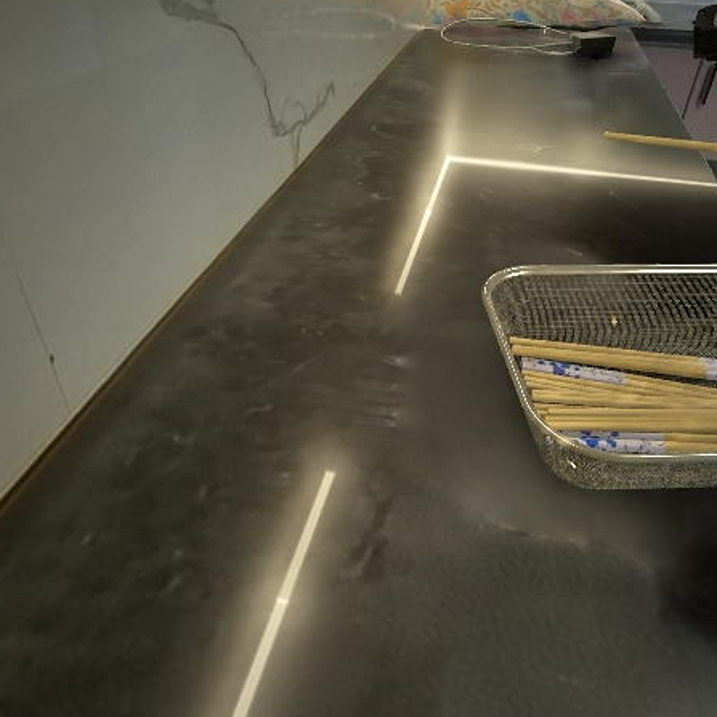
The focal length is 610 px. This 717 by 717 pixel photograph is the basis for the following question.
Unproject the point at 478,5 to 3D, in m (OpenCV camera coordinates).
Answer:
(0.323, -0.941, 1.658)

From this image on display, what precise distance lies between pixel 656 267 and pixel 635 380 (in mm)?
99

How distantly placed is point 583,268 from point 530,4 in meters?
1.48

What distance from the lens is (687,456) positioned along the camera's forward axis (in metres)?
0.32

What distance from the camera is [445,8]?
66.03 inches

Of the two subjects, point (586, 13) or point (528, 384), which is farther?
point (586, 13)

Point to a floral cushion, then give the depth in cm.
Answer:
(546,5), 163.4 cm

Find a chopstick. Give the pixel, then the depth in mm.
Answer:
(687,143), 544 mm

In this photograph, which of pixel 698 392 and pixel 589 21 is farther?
pixel 589 21

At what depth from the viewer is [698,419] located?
41.8 centimetres

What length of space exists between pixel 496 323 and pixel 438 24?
60.27 inches

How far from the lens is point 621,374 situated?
18.38 inches

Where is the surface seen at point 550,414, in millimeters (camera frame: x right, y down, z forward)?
(135, 40, 426)

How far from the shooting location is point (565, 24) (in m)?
1.61

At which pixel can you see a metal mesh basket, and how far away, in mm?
(640, 459), 322 mm

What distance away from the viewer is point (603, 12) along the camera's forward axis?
1.63 m

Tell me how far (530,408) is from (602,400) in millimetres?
113

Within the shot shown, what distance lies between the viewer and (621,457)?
322 mm

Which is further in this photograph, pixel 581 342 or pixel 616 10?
pixel 616 10

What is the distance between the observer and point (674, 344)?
0.51 m
